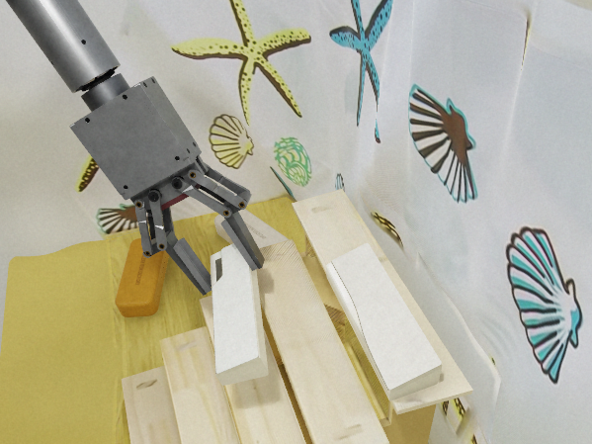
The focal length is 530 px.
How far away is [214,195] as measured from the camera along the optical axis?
1.837ft

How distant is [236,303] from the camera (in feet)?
1.765

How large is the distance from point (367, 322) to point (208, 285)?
7.37 inches

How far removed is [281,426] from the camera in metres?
0.565

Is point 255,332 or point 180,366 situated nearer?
point 255,332

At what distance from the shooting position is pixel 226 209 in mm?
535

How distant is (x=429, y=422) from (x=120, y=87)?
1.442 feet

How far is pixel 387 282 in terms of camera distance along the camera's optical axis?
1.664 ft

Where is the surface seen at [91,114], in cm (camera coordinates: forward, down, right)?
(50.7, -9.2, -18.2)

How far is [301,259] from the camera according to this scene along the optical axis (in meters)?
0.669

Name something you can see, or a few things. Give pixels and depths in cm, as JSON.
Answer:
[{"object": "orange glasses case", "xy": [135, 276], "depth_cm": 93.5}, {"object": "white flat case", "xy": [232, 274], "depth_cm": 56.7}, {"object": "white rectangular box", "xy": [419, 366], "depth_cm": 43.8}]

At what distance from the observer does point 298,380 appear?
0.540m

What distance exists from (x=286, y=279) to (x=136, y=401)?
0.295 meters

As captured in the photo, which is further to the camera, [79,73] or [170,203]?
[170,203]

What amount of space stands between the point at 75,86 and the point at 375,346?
1.143 ft

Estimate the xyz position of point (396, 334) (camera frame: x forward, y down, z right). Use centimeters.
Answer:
(46.6, 10.3, 9.1)

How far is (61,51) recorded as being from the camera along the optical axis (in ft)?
1.586

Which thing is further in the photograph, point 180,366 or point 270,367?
point 180,366
